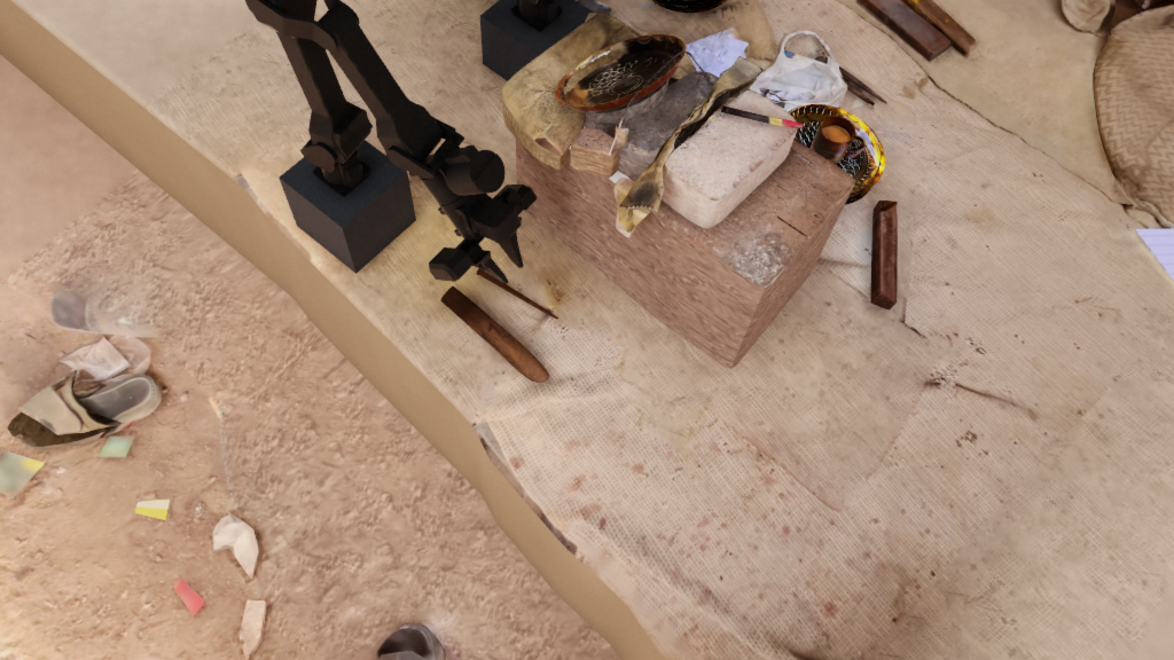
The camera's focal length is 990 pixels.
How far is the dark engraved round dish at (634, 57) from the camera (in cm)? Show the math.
Physical size ~ 19.9 cm
Edges: (560, 104), (684, 42)
Apparent size = sqrt((684 - 560)**2 + (104 - 42)**2) = 139 px
Depth = focal length * physical size / apparent size = 990 * 19.9 / 139 = 141.7 cm
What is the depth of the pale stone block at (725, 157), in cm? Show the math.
Physical size ~ 21.7 cm
Edges: (673, 208), (780, 106)
Apparent size = sqrt((780 - 673)**2 + (208 - 106)**2) = 148 px
Depth = focal length * physical size / apparent size = 990 * 21.7 / 148 = 145.2 cm
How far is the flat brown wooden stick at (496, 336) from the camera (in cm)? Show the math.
Physical size ~ 21.6 cm
Edges: (447, 291), (546, 381)
Apparent size = sqrt((546 - 447)**2 + (381 - 291)**2) = 134 px
Depth = focal length * physical size / apparent size = 990 * 21.6 / 134 = 159.6 cm
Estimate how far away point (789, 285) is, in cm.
152.5
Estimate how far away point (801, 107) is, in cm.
176.0
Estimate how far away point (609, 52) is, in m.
1.513
